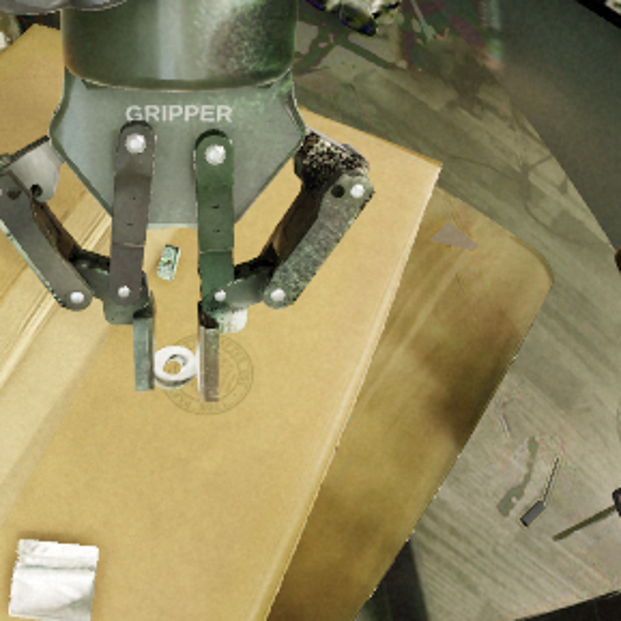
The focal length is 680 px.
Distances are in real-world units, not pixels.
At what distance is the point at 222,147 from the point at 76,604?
221 mm

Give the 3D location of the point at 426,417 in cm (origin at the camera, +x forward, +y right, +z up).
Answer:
(67.7, 11.9, -10.7)

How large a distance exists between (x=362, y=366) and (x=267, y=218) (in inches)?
4.61

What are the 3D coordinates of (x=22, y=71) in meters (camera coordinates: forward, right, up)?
(0.482, -0.220, 0.194)

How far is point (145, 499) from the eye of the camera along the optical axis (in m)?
0.33

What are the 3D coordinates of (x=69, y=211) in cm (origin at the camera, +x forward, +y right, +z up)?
(41.5, -15.3, 6.6)

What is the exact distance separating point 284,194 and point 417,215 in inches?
3.65

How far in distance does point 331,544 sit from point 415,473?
112 mm

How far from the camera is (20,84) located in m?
0.47

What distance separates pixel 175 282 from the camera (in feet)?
1.31

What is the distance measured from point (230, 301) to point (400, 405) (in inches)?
18.01

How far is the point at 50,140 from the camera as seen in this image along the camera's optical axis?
0.20m

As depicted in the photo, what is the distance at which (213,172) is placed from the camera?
21.2 centimetres

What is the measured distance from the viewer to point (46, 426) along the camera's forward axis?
337mm

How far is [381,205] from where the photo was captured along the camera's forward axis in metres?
0.46

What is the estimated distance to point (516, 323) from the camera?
30.19 inches

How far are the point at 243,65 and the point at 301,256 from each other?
7.7cm

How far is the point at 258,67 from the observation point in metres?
0.18
